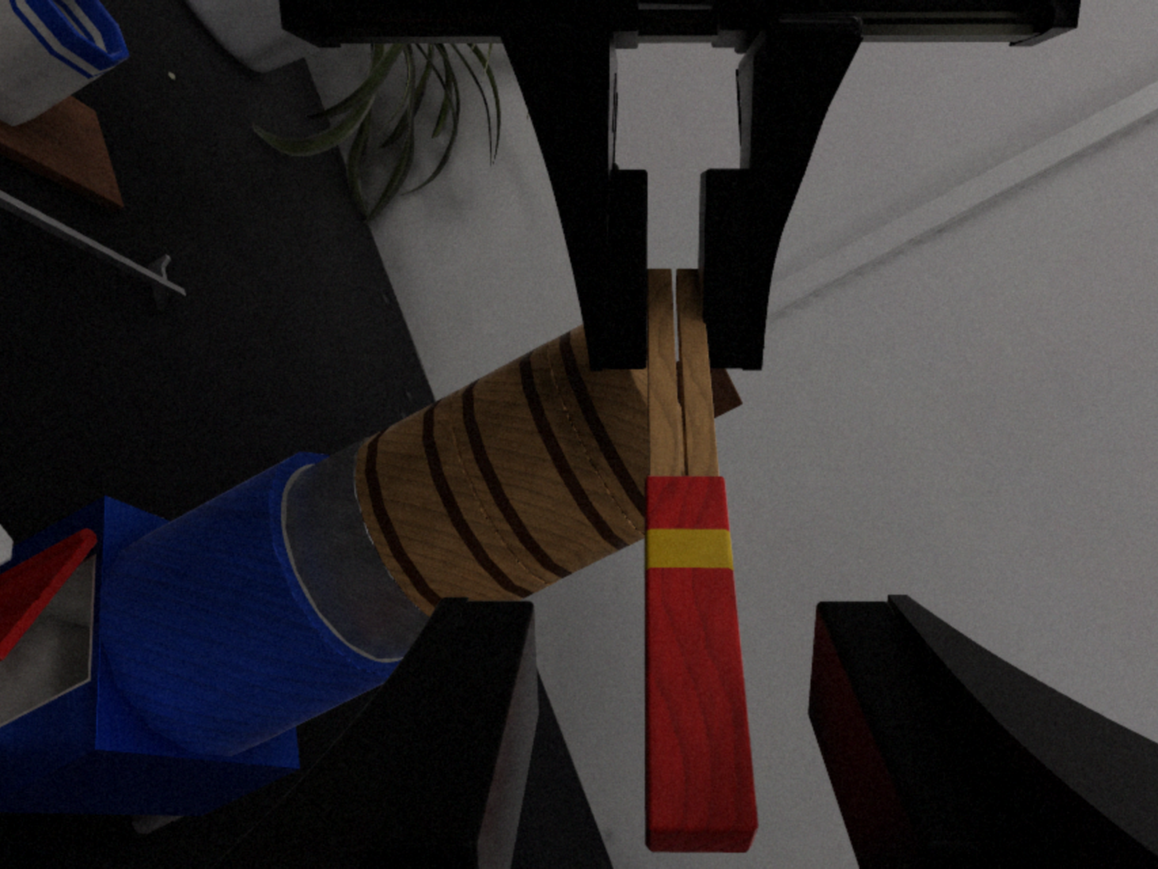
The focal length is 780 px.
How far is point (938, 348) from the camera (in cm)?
69.9
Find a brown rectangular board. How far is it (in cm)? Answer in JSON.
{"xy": [68, 126], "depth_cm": 44.5}
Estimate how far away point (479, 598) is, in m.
0.244
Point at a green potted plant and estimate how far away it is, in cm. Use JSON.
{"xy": [359, 150], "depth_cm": 87.0}
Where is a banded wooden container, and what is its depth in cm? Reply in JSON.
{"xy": [433, 492], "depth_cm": 23.2}
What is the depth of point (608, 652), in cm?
71.4
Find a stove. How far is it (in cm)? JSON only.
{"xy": [185, 614], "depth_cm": 23.7}
